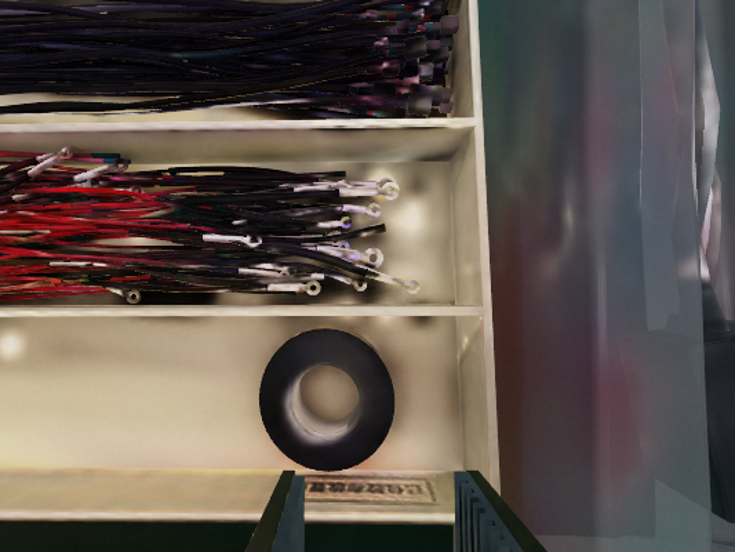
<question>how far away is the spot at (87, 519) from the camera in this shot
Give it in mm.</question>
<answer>151mm</answer>
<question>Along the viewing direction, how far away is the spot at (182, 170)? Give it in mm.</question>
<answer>186mm</answer>
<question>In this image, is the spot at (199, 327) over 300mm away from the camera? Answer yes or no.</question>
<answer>no</answer>
